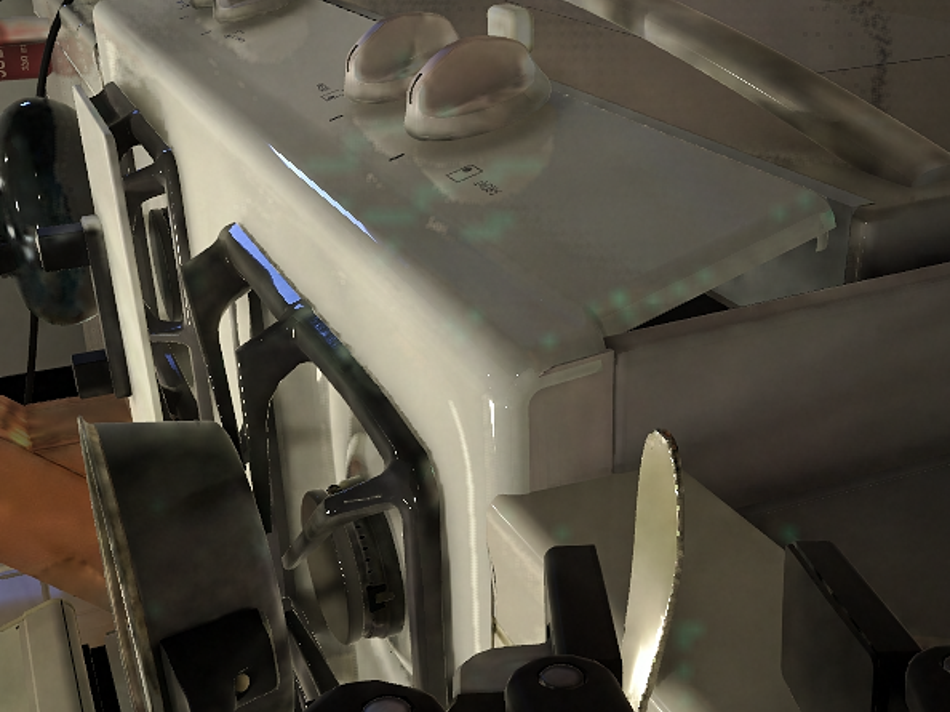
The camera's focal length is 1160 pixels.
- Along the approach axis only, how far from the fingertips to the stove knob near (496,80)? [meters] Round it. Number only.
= 0.28
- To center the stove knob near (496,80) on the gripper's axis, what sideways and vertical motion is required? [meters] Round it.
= left 0.02; up 0.08
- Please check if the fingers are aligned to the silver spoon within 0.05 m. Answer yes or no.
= yes
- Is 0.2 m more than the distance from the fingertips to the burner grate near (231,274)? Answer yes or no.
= no
